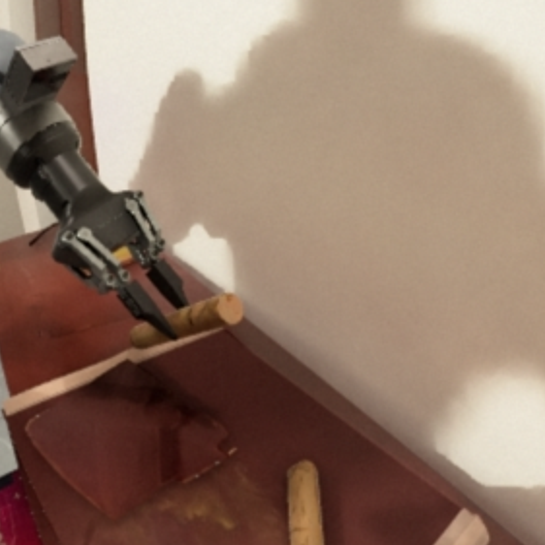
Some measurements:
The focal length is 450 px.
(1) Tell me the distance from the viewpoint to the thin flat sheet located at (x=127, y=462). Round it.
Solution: 34 cm.
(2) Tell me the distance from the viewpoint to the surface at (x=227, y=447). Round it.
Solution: 36 cm.
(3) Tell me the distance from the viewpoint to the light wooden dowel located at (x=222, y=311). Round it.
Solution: 31 cm.
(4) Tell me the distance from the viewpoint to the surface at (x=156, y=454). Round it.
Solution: 35 cm.
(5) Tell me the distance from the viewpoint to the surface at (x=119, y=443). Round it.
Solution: 36 cm.
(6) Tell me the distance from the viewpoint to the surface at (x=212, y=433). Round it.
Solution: 37 cm.
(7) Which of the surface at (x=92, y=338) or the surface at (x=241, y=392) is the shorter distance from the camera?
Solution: The surface at (x=241, y=392).
